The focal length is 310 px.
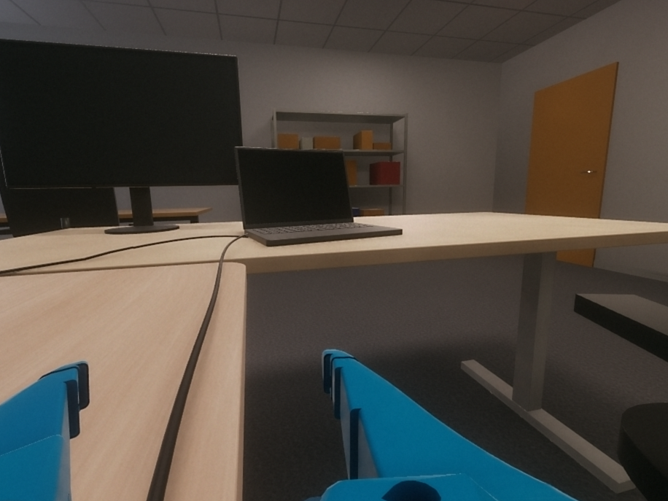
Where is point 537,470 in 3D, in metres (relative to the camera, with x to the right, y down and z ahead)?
(0.609, 0.663, 0.971)

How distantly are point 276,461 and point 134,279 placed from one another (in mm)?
898

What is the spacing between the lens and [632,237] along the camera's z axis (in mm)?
686

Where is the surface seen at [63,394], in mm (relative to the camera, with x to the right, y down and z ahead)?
(-57, 30, 61)

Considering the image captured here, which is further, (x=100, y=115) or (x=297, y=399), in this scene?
(x=297, y=399)

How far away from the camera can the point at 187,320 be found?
23.1 centimetres

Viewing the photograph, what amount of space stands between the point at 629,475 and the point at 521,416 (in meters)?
0.837

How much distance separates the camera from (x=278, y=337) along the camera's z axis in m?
1.836

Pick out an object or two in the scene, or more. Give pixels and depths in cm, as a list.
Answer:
- laptop (304,179): 83.9 cm

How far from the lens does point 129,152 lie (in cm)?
83.0

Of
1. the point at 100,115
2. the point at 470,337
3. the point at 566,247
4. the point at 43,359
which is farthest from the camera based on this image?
the point at 470,337

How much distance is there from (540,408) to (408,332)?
789 mm

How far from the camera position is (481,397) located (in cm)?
130.8

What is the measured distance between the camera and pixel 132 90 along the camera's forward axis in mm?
808

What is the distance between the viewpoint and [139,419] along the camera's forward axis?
12.8 centimetres

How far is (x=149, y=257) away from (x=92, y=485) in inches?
17.52

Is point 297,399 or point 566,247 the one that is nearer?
point 566,247

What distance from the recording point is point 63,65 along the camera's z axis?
756 millimetres
